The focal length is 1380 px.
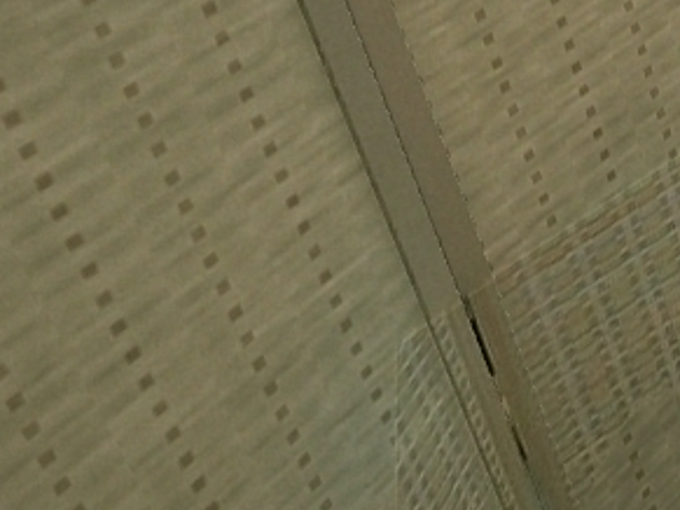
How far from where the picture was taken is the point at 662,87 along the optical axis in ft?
3.218

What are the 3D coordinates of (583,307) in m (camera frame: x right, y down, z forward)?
(0.170, 0.037, 0.962)

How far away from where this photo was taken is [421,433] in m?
0.880

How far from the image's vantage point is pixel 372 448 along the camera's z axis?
853mm

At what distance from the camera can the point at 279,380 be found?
2.631 ft

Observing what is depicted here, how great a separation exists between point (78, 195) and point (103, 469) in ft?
0.457

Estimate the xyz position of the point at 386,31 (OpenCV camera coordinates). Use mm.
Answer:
(28, -134, 829)

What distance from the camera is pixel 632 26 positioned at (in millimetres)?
955

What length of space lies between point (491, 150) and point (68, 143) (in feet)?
0.979

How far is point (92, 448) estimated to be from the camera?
0.726 meters

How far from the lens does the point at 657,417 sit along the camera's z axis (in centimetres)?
102.3

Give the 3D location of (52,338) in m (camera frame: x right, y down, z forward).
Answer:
(-0.138, 0.040, 0.707)

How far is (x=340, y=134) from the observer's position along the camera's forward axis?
820 mm

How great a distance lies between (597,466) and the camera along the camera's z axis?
991 mm
